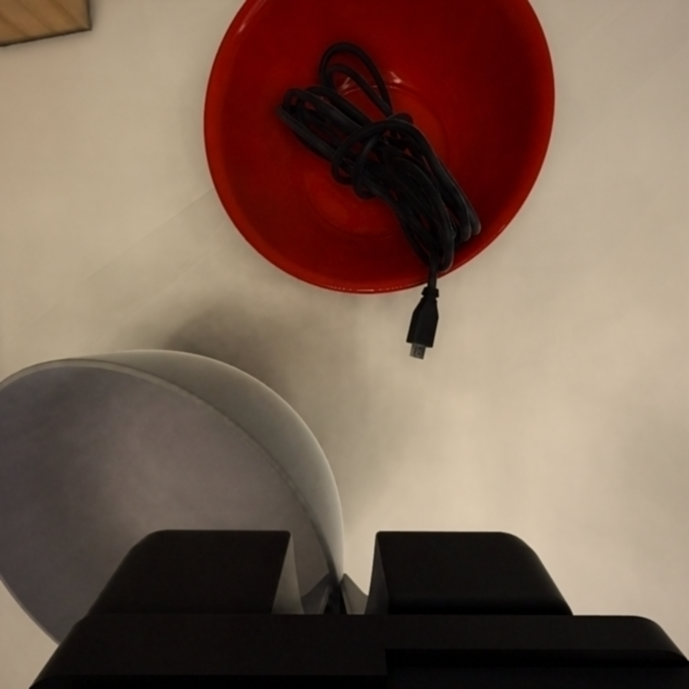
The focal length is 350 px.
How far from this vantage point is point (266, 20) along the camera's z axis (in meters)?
0.17

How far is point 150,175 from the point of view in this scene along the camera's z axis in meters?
0.23

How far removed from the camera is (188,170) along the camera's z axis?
227 millimetres

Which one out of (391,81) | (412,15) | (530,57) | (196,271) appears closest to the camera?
(530,57)

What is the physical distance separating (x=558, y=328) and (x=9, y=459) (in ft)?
0.96

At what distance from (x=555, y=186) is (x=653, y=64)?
0.259 ft

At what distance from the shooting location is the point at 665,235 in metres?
0.20

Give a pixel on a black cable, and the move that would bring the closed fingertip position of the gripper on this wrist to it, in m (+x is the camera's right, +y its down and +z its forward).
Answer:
[387, 149], offset (0.023, -0.183, 0.022)

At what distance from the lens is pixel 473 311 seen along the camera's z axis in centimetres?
21.3

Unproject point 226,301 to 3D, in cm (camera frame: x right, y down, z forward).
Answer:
(-7.8, -2.9, 23.1)

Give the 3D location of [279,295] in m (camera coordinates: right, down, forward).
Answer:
(-0.042, -0.032, 0.226)

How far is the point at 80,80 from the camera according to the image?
23.0cm

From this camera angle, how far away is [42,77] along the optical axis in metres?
0.23

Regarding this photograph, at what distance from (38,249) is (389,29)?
0.26 metres

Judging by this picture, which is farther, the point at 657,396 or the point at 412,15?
the point at 657,396

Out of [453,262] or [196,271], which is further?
[196,271]

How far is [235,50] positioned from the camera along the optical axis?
6.67 inches

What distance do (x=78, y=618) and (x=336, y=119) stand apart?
0.28 metres
